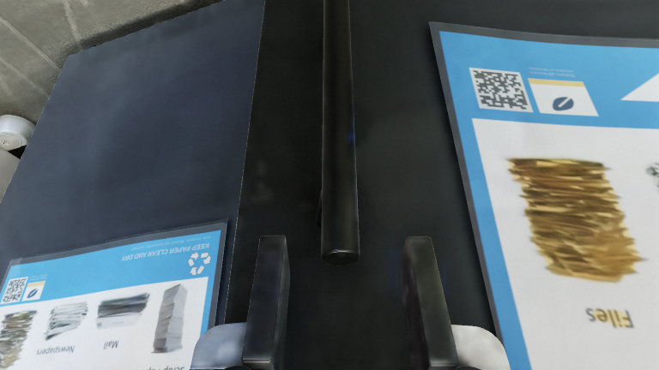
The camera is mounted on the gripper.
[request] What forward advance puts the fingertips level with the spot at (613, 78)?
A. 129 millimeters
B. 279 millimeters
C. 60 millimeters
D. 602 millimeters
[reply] A
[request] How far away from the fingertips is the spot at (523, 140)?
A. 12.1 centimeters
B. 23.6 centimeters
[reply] A
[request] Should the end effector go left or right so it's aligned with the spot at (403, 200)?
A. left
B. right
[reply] B
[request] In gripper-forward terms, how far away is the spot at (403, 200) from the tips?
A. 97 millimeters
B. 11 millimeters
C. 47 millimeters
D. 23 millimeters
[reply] C
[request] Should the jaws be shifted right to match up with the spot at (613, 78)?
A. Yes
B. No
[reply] A
